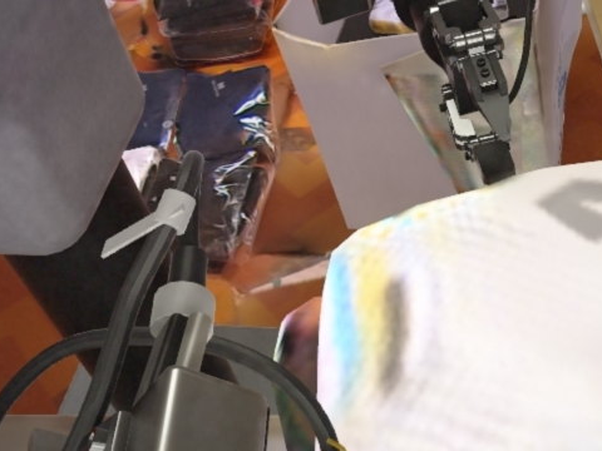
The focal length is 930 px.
Is the spot at column 423, row 424 in excess of 54 centimeters from the lens? Yes or no? No.
How far does the camera sit from the spot at column 386, row 431? Approx. 42.3 centimeters.
Tell me the distance from the camera to the spot at column 503, row 266. Approx. 46.8 centimeters.
Which one is more in the foreground, the spot at column 99, row 313 or the spot at column 381, row 154? The spot at column 99, row 313.
Determine the distance from the spot at column 503, row 266 to the spot at column 386, row 431. Approx. 10.7 centimeters.
